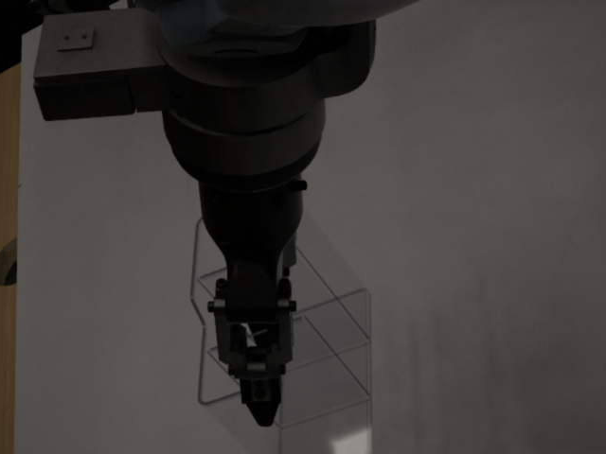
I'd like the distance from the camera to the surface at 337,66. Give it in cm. 76.6
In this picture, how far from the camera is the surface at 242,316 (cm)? 84.2
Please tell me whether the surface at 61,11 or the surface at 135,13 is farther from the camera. surface at 61,11
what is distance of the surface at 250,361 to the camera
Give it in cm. 87.6
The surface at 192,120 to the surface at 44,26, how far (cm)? 8.2
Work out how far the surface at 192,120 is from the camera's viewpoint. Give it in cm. 77.1
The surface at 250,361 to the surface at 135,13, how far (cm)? 19.1
